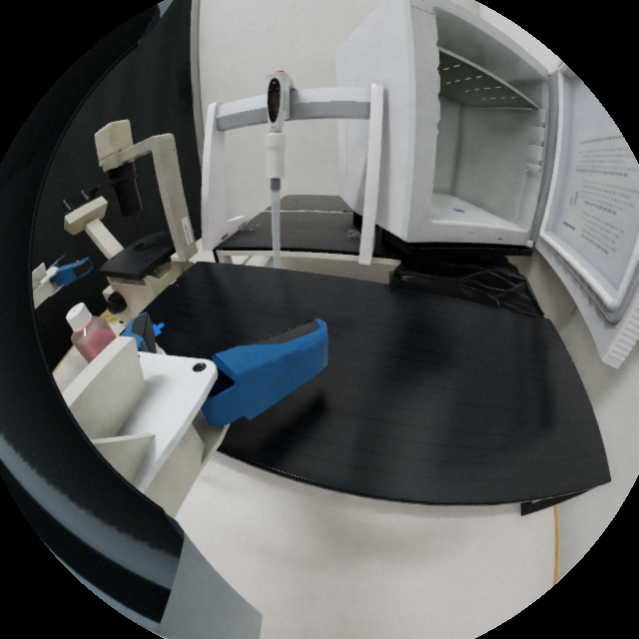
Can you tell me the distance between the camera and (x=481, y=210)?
0.400 meters

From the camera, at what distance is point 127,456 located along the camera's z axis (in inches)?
2.12

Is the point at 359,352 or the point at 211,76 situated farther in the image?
the point at 211,76

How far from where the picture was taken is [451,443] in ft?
0.472

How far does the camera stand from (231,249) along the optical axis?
0.391 metres

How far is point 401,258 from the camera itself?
34.4 cm

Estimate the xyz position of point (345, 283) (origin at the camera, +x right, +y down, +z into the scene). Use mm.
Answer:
(32, -45, 296)

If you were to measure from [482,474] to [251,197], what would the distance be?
0.997m

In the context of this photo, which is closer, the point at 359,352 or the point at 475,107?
the point at 359,352

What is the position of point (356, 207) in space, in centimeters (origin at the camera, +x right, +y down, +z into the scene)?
(6.9, -20.8, 41.7)

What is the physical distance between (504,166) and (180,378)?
0.594 metres

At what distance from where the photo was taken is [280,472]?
13.6 cm

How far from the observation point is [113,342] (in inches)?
3.15

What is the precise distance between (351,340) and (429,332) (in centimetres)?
8.1

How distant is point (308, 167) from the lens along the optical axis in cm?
72.7

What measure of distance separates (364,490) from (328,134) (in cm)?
87.3

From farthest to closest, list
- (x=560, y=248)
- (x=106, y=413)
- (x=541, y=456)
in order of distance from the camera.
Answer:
(x=560, y=248) > (x=541, y=456) > (x=106, y=413)
